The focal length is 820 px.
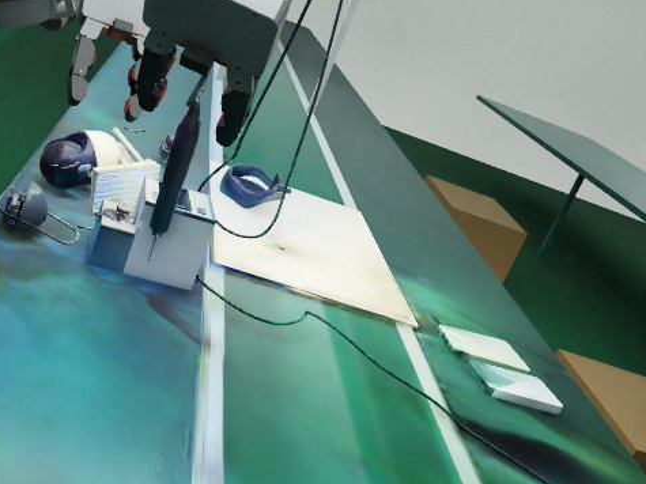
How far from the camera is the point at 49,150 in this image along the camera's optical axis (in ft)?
5.44

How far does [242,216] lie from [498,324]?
2.206ft

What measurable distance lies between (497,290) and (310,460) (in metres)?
1.22

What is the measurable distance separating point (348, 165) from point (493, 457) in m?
1.72

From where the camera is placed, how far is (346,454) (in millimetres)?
1202

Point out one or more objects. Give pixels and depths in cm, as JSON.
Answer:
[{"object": "dark blue headband", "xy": [237, 192], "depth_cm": 201.5}]

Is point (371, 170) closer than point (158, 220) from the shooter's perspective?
No

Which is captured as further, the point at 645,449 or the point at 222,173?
the point at 645,449

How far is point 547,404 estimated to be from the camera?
1.62m

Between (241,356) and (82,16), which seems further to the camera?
(82,16)

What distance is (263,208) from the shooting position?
2.06 m

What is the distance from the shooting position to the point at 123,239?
1424 mm

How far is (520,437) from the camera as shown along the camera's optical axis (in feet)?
4.86

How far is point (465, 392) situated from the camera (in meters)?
1.56

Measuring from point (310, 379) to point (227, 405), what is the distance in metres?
0.21

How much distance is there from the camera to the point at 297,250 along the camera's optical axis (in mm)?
1878

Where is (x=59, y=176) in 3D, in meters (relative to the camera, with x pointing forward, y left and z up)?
(1.644, 0.537, 0.134)

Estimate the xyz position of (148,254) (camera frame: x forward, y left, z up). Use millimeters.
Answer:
(1446, 310, -23)
